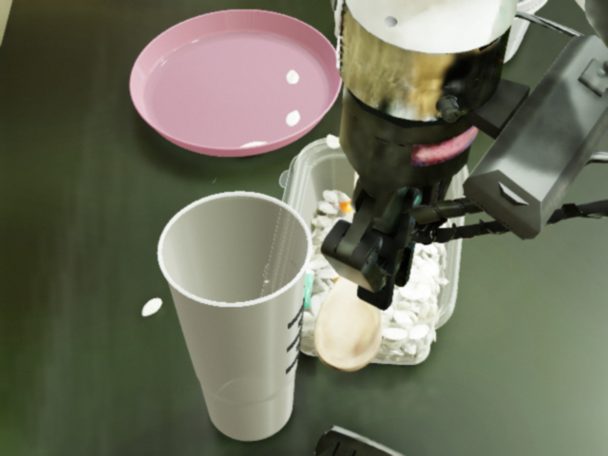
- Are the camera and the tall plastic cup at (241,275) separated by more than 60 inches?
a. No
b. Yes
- a
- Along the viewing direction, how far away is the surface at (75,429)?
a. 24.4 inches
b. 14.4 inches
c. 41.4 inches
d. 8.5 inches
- c
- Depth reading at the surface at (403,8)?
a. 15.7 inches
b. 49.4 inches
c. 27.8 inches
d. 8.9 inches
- c
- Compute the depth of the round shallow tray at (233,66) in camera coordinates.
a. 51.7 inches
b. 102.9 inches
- a
